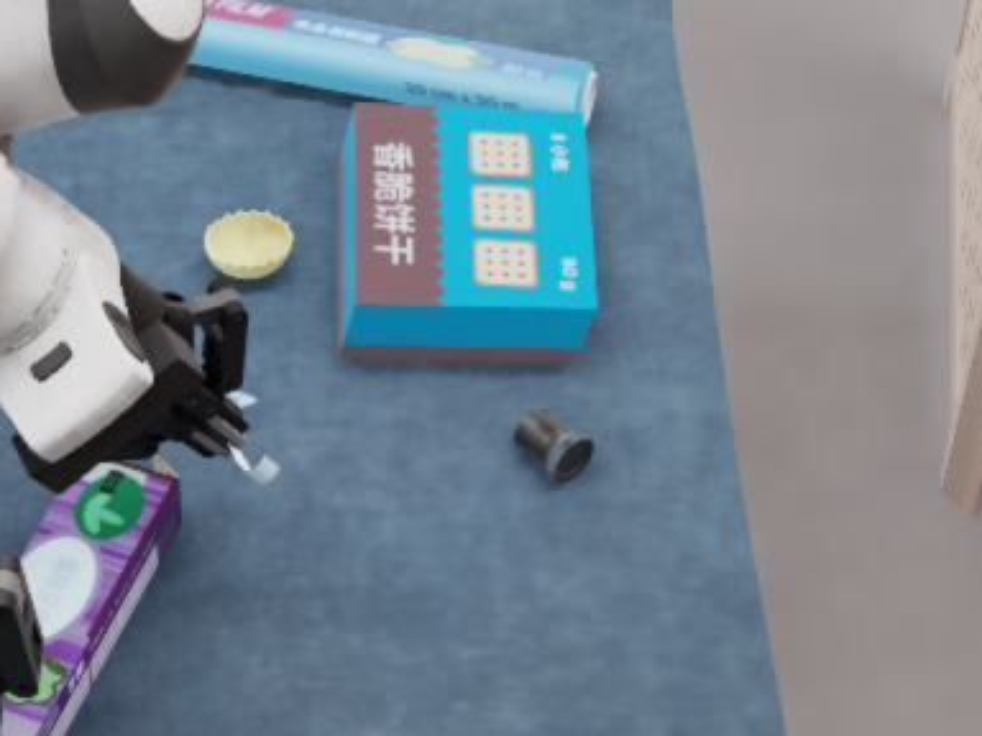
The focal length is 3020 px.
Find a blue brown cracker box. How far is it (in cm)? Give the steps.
Position in the image: (479, 185)
Edge pixels: (338, 232), (593, 232)
Size in the image = 593 - 338 = 255 px
Physical size ≈ 14.7 cm
Distance from the camera = focal length · physical size / size in the image = 3020 · 14.7 / 255 = 174.1 cm
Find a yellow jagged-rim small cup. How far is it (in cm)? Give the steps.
Position in the image: (264, 249)
Edge pixels: (205, 244), (291, 244)
Size in the image = 291 - 205 = 86 px
Physical size ≈ 5.0 cm
Distance from the camera = focal length · physical size / size in the image = 3020 · 5.0 / 86 = 175.6 cm
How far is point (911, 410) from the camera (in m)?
2.637
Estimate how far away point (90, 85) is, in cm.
131.4
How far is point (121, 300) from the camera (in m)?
1.390
